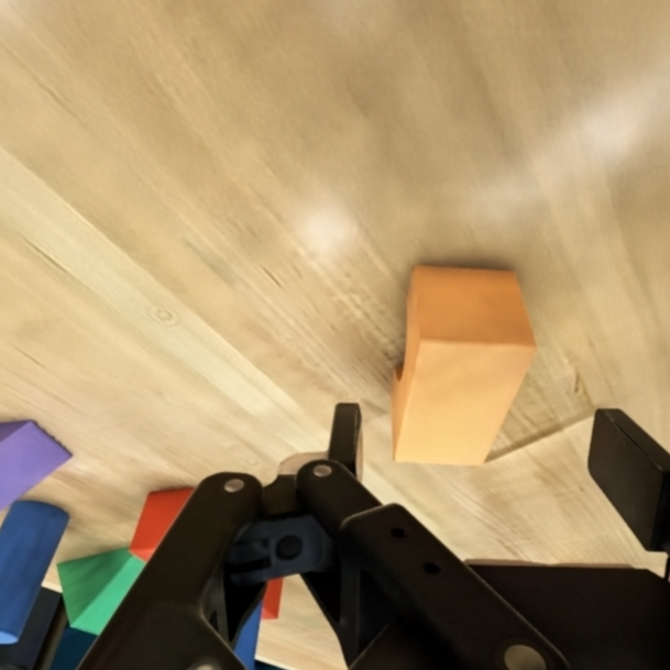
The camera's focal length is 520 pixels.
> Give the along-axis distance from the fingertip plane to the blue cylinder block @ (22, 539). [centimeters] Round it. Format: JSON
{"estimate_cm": 12}
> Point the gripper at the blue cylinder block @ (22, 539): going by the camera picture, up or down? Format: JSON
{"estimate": "down"}
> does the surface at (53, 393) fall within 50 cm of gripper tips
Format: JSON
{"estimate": true}
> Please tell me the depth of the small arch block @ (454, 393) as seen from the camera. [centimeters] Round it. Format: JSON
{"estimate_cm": 18}
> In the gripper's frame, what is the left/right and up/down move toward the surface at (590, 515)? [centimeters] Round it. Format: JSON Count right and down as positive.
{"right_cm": 11, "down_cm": 13}
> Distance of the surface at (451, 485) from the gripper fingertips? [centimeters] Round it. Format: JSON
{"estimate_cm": 16}
